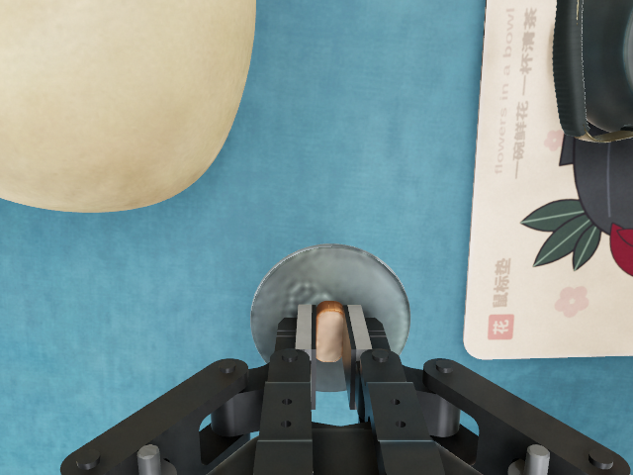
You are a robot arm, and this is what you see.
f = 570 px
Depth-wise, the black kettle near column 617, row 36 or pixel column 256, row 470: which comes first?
Pixel column 256, row 470
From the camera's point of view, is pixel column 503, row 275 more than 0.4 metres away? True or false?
False
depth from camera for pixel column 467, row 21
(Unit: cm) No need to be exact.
30 centimetres
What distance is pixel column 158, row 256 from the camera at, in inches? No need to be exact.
13 inches
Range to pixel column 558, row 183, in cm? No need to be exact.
32 centimetres
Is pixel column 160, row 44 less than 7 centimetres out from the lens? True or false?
False
